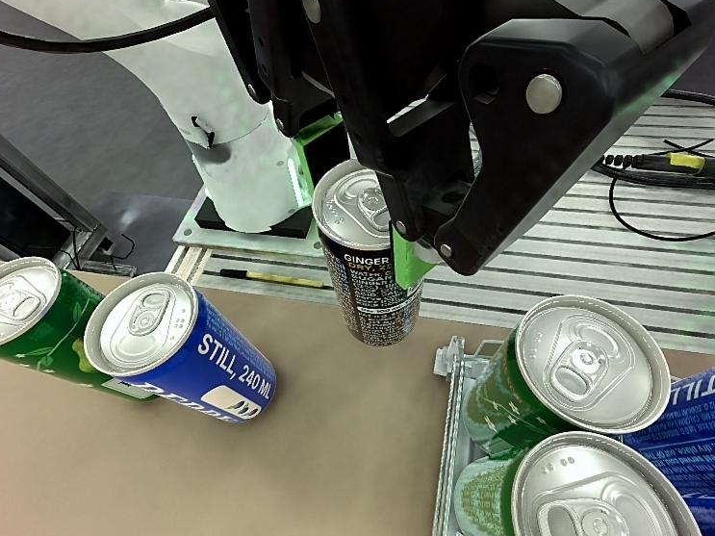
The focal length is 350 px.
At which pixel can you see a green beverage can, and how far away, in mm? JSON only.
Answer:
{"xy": [590, 371], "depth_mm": 126}

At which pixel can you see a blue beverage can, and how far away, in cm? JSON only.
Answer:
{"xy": [180, 339], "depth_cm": 15.9}

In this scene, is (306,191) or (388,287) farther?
(306,191)

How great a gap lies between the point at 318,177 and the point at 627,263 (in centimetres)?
48.2

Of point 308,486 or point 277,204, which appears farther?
point 277,204

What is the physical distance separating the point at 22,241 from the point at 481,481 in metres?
1.672

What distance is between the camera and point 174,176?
178.9 centimetres

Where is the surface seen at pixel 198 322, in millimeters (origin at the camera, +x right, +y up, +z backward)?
(-75, -26, -164)

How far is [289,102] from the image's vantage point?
0.117m

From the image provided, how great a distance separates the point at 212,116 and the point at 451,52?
35.6 centimetres

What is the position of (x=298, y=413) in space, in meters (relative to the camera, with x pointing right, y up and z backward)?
(-0.044, -0.109, -0.261)

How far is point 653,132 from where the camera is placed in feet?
1.890

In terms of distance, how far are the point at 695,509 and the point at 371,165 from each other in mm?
181

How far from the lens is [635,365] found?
12.7 centimetres

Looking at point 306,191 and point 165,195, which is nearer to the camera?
point 306,191

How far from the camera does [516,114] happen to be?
0.164 ft

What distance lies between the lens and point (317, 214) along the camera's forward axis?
14.4 centimetres

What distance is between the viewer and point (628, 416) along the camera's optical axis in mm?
119

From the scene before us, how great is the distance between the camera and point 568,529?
10.4 cm
